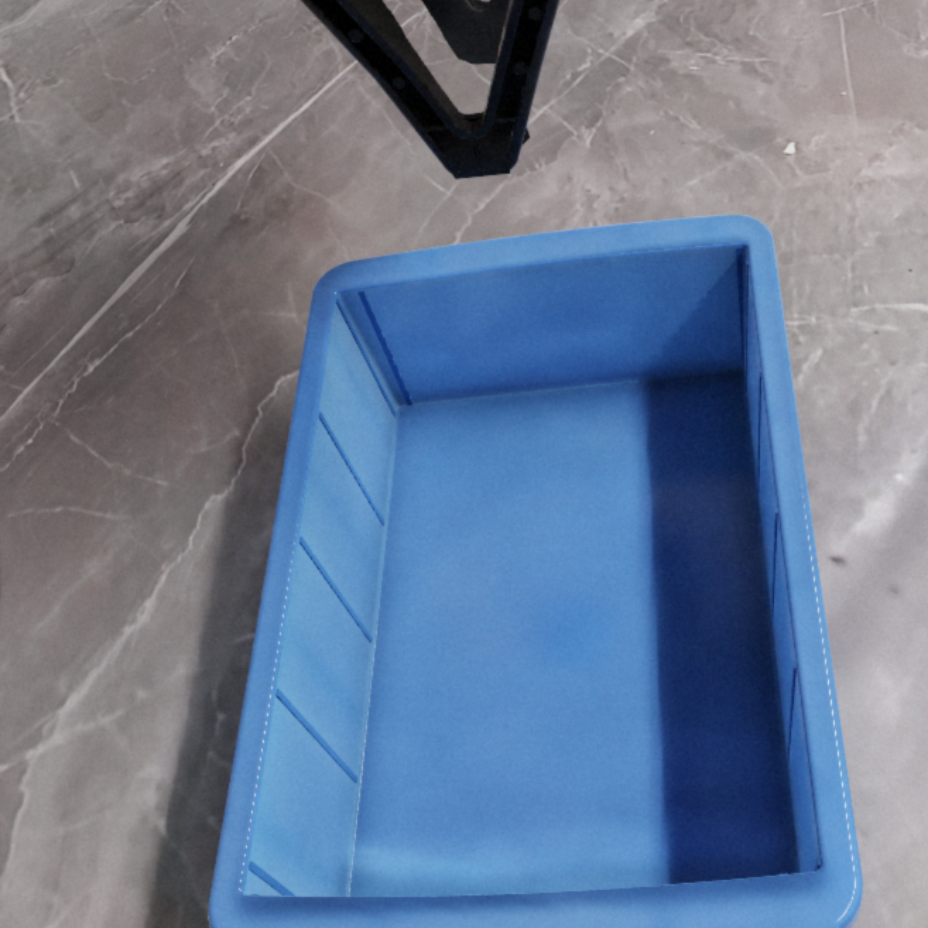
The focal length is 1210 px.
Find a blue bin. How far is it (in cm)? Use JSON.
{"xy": [476, 506], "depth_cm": 36.5}
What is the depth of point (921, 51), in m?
0.457
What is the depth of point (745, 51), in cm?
47.5
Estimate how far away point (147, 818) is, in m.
0.329
